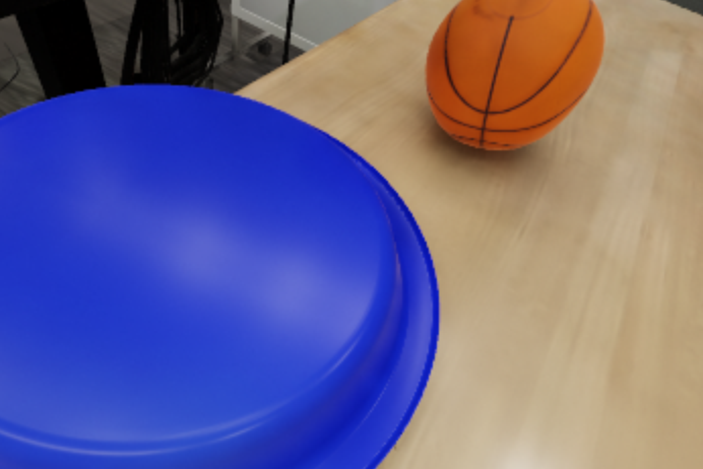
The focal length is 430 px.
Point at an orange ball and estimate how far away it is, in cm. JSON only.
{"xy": [510, 84], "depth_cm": 20.2}
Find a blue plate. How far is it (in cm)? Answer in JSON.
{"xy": [49, 390], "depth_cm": 11.4}
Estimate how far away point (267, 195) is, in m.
0.17
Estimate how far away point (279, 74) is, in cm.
27.0
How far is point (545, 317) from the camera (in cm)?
19.0
